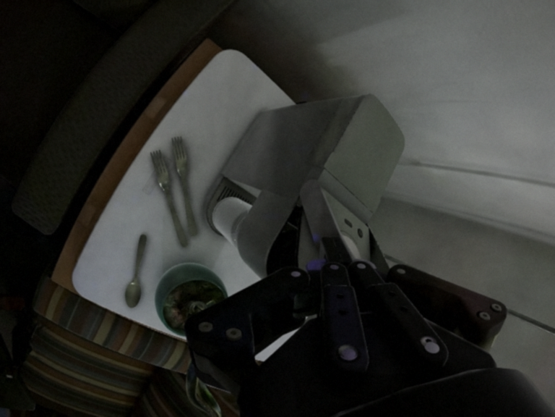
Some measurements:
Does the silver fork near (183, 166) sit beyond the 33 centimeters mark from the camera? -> Yes.
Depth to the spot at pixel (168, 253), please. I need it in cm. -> 52.1 centimeters.
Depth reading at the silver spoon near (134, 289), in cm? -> 49.6 centimeters.
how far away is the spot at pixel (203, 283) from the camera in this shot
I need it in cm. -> 47.5 centimeters.
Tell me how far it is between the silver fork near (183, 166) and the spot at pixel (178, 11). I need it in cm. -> 34.1 centimeters.
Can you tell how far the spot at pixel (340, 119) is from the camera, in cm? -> 31.8 centimeters.
